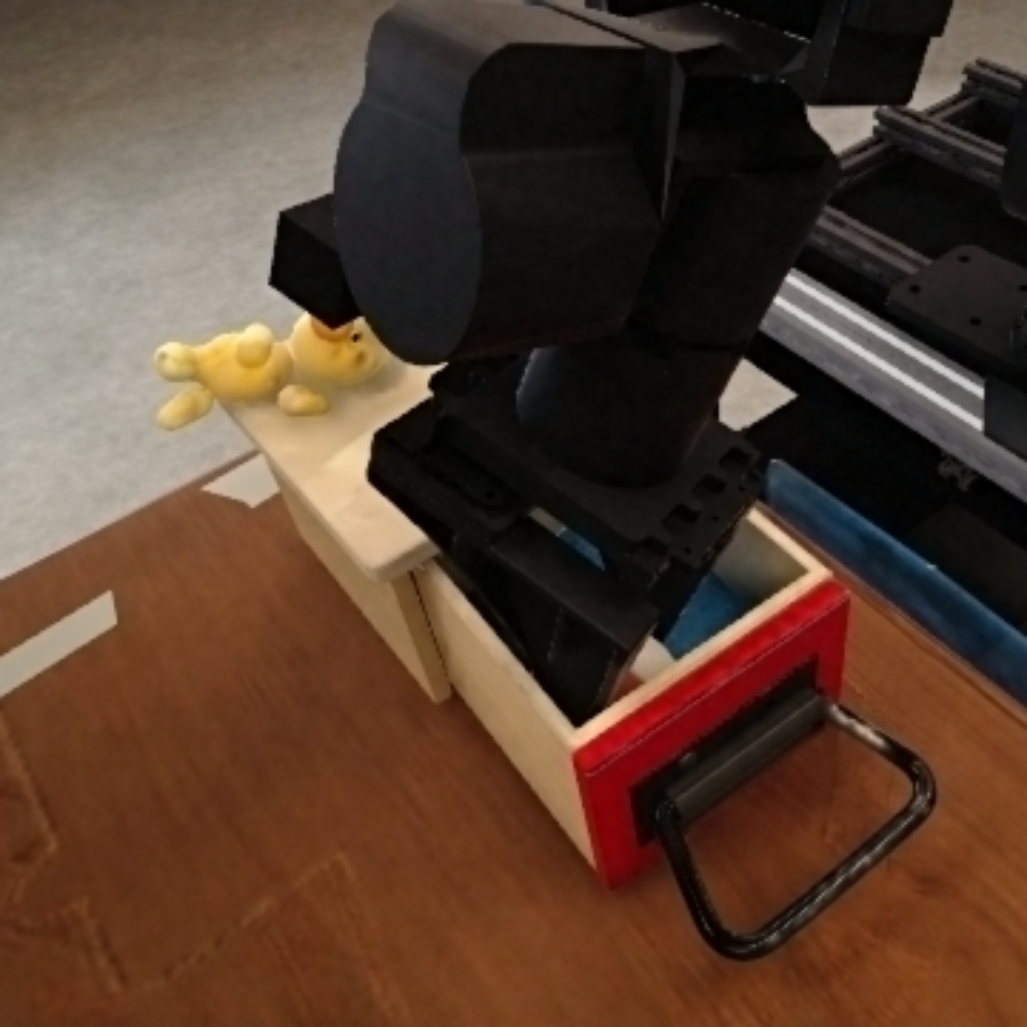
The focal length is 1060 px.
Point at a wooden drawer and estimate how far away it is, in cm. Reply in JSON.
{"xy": [671, 746], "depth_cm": 35.0}
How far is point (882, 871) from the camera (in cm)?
38.6
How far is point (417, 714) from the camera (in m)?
0.449
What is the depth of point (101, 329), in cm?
183.5
